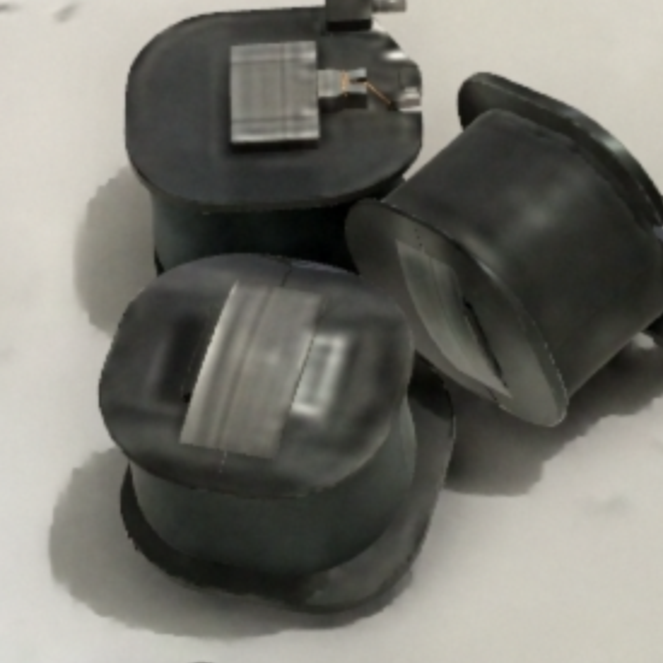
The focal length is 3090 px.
Query: Which sits in front relative to the camera, the spot at x=80, y=208 or the spot at x=382, y=591?
Result: The spot at x=382, y=591
Query: Kindly provide the distance between the spot at x=654, y=577 and the spot at x=382, y=591. No need to be exact. Write numbers in words.
Result: One inch
Query: Give the depth of the spot at x=425, y=531 relative to the camera. No need to be exact. Write numbers in words.
Result: Twelve inches
Query: In this picture, how far from the camera is the spot at x=654, y=577? No need to be exact. Write numbers in words.
Result: Twelve inches
Query: What's the camera depth reading for the spot at x=283, y=652? No need to be exact. Write numbers in words.
Result: Twelve inches
Query: For the log: distance between the spot at x=408, y=148 and the spot at x=283, y=652? No need to be exact. Write numbers in words.
Result: Two inches
